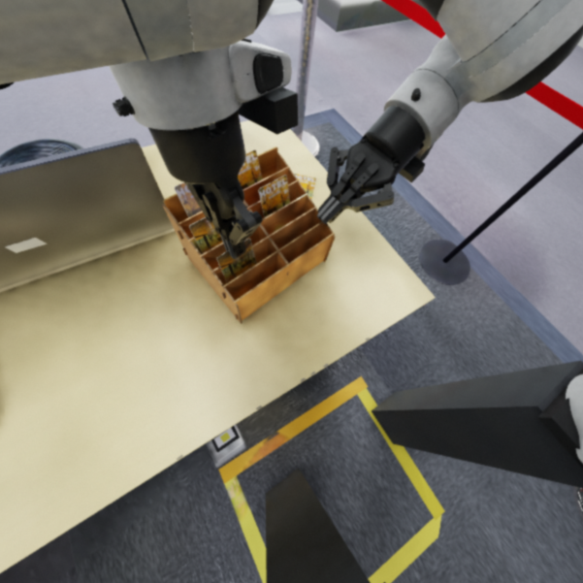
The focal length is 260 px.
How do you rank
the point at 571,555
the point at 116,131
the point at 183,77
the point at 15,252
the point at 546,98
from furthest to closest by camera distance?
the point at 116,131 → the point at 571,555 → the point at 546,98 → the point at 15,252 → the point at 183,77

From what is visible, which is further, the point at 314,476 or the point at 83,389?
the point at 314,476

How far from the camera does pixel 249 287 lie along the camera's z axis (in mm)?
411

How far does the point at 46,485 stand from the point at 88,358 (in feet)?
0.499

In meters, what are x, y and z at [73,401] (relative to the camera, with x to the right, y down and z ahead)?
(-0.300, 0.151, 0.359)

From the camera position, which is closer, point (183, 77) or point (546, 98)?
point (183, 77)

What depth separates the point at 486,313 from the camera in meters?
1.324

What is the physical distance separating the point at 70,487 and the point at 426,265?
1.536 m

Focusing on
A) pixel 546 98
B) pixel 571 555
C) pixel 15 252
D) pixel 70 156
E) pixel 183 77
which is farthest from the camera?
pixel 571 555

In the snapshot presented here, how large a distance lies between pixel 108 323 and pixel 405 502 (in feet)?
3.779

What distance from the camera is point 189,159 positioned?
20.9 centimetres

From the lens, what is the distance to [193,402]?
37.2 cm

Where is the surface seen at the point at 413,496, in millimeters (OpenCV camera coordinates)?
(455, 762, 963)

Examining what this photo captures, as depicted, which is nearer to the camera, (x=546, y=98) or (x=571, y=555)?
(x=546, y=98)

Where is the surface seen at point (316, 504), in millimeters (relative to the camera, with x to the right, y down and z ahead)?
(58, 483, 587)

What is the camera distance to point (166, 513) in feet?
2.886

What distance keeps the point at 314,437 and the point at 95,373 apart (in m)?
0.869

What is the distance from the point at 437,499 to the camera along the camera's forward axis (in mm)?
966

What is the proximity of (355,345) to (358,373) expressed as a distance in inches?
30.72

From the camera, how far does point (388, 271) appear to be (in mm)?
498

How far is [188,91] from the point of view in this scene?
16.8 centimetres

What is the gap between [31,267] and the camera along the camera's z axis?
387 millimetres

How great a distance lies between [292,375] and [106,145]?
357 millimetres
